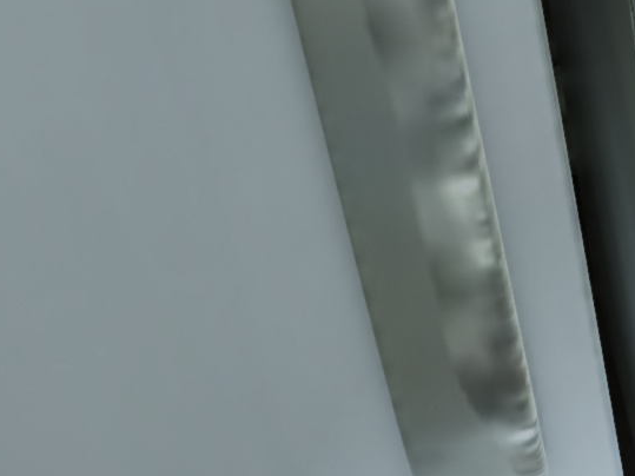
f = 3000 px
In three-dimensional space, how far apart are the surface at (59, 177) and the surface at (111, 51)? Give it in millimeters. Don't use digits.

Fifty millimetres

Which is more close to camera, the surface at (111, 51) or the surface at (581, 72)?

The surface at (111, 51)

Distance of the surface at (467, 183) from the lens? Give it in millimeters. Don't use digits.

Eight hundred seventy millimetres

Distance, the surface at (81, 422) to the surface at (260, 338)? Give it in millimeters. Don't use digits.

Sixty-seven millimetres

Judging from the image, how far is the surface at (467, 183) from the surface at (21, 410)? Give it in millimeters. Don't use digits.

One hundred eighty-eight millimetres

